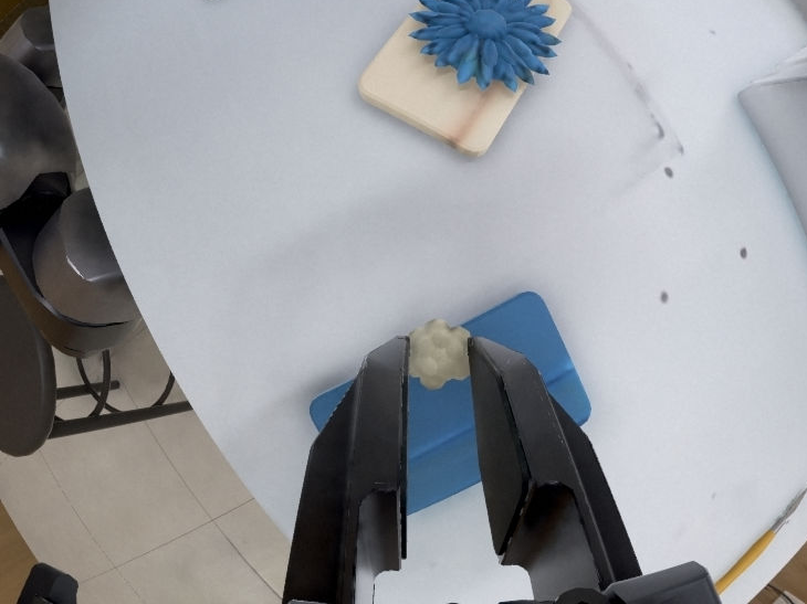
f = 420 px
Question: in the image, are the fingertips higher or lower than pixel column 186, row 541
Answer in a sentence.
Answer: The fingertips are higher in the image.

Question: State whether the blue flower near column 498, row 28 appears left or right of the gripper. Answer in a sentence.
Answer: To line up with the blue flower near column 498, row 28, the gripper must shift right.

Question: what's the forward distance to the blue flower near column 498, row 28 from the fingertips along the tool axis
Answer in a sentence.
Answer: Looking down the gripper's axis, the fingertips are behind the blue flower near column 498, row 28 by 0.075 m.

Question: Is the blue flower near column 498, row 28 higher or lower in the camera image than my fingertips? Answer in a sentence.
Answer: The blue flower near column 498, row 28 is higher in the camera image.

